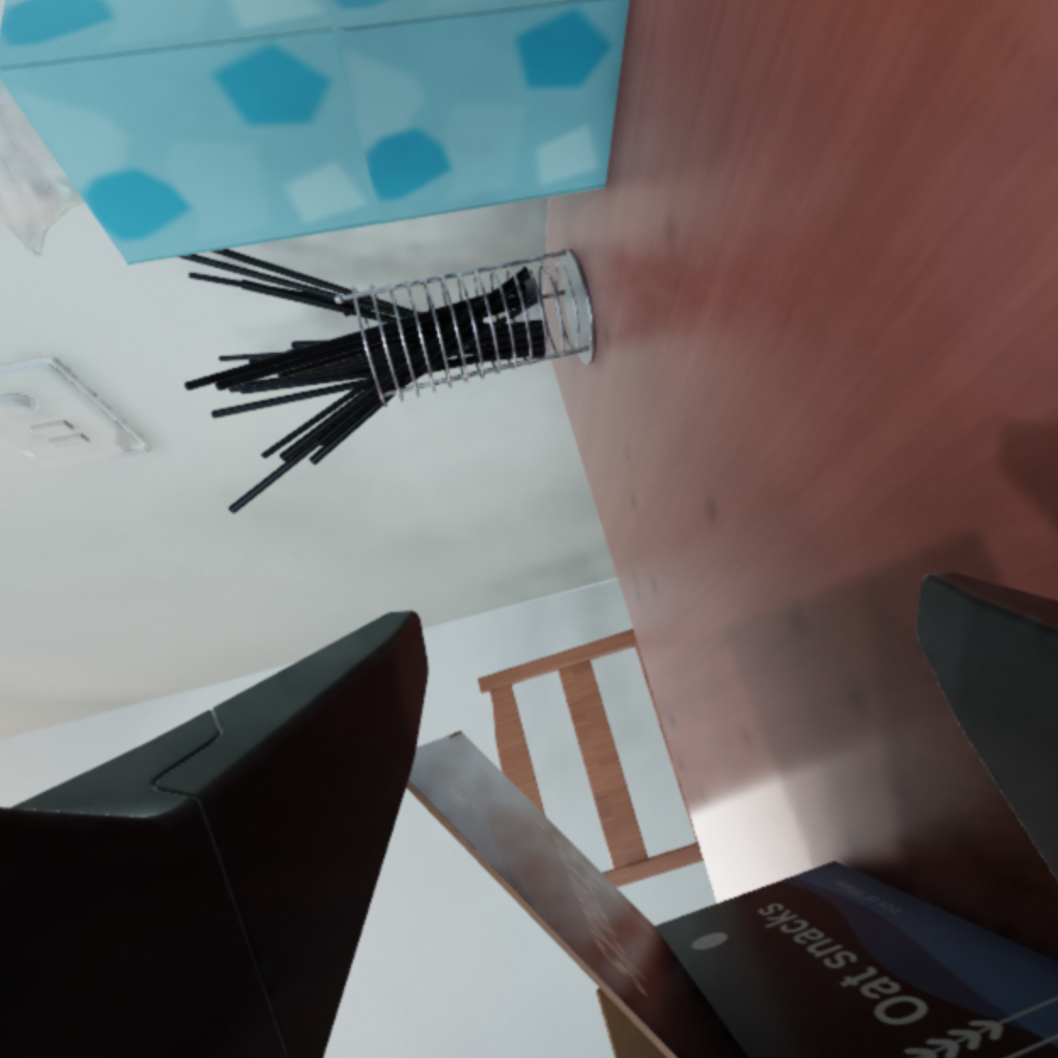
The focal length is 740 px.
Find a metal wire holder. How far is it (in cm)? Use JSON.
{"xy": [582, 341], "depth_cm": 57.4}
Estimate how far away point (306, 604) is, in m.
1.420
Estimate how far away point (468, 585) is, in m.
1.624
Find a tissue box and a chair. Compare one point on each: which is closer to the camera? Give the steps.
Tissue box: pixel (475, 14), depth ≈ 31.5 cm
Chair: pixel (609, 775), depth ≈ 129.0 cm
Depths: 31.5 < 129.0
Closer: tissue box
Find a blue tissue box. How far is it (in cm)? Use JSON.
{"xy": [251, 100], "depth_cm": 32.2}
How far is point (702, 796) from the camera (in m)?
0.576
